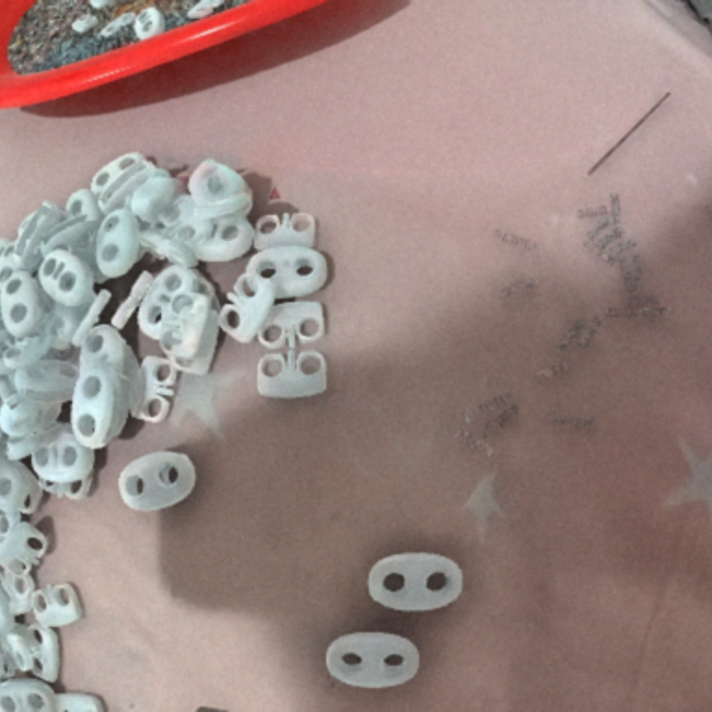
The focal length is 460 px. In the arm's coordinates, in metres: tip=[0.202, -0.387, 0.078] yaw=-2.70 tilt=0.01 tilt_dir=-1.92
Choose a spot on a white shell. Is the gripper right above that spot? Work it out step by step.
White shell: pixel (375, 673)
Spot straight below the gripper: (372, 684)
Gap right in the image ≈ 0.000 m
Gap up in the image ≈ 0.007 m
Image right, in the arm's axes = (cos(yaw), sin(yaw)) = (cos(-2.70), sin(-2.70)) = (-0.904, -0.427)
Image up, in the arm's axes = (-sin(yaw), cos(yaw)) = (0.427, -0.904)
Move = gap right × image right + gap up × image up = 0.000 × (-0.904, -0.427) + 0.007 × (0.427, -0.904) = (0.003, -0.006) m
New position = tip + move = (0.202, -0.387) + (0.003, -0.006) = (0.205, -0.393) m
Distance to move = √(0.003² + (-0.006)²) = 0.007 m
Lined up (within 0.02 m)? 0.007 < 0.02, so yes
